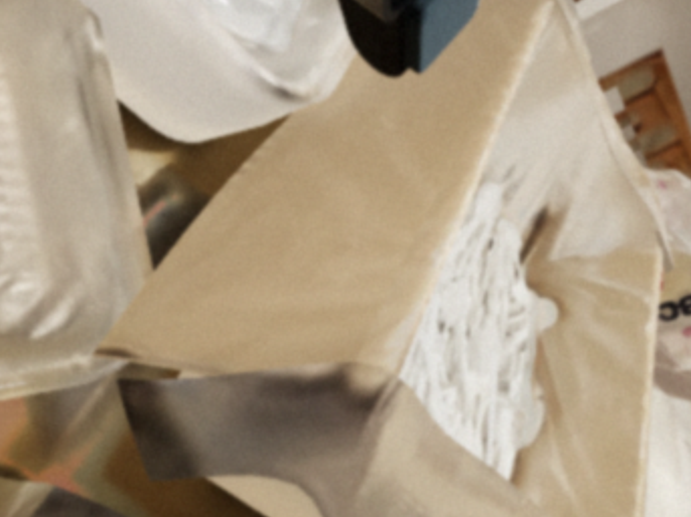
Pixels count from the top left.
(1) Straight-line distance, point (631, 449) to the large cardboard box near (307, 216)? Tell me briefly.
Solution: Estimated: 23.3 centimeters.
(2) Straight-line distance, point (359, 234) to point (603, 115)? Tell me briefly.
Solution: Estimated: 25.2 centimeters.
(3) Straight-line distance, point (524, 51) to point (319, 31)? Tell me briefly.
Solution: Estimated: 11.2 centimeters.
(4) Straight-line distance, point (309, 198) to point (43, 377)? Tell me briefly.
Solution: Estimated: 11.4 centimeters.
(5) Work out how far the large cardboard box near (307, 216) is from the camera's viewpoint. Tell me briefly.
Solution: Looks like 22.1 centimeters.
